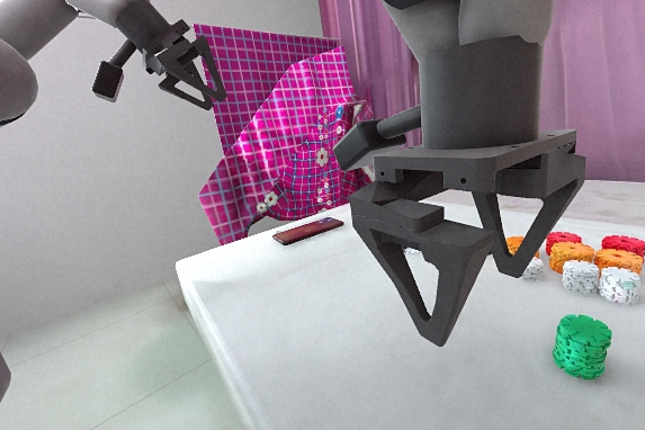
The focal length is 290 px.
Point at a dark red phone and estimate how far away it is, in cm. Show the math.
Location: (324, 223)
Opposite edges: (276, 241), (338, 220)
Size in pixels = √((338 - 276)² + (241 - 220)²) = 65 px
Physical size ≈ 16.2 cm
Distance from the camera = focal length × physical size / size in pixels = 290 × 16.2 / 65 = 72.3 cm
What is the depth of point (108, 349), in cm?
111.4
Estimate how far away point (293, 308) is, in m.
0.402
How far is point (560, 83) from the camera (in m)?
0.795
